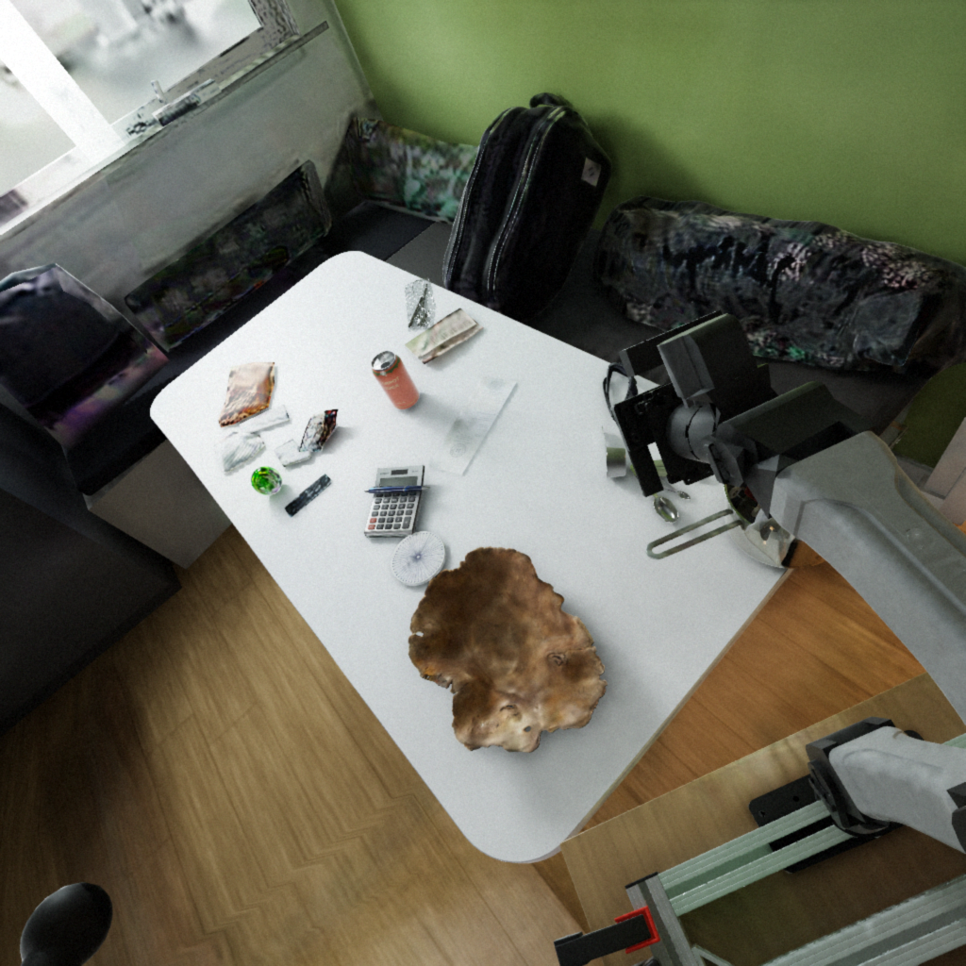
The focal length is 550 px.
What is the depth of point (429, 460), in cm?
110.5
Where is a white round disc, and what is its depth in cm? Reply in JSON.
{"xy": [425, 560], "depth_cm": 96.3}
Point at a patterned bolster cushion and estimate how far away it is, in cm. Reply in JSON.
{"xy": [681, 261], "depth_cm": 129.2}
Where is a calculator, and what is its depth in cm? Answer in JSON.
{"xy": [387, 509], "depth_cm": 104.4}
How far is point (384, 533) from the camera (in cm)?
102.1
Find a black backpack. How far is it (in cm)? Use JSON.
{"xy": [539, 185], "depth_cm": 137.5}
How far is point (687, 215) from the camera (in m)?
1.33
